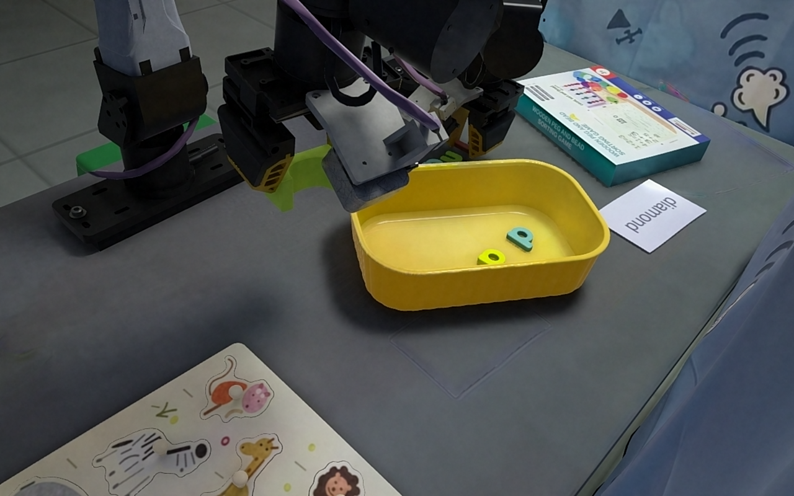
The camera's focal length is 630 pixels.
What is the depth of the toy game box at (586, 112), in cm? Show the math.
Physical span ≈ 22.3 cm
Endpoints: (534, 77), (669, 169)
Apparent span = √((669 - 534)² + (169 - 77)²) = 163 px
Depth = focal length × physical span / apparent span = 630 × 22.3 / 163 = 86.2 cm
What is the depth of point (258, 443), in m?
0.46
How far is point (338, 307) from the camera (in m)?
0.58
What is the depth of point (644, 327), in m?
0.59
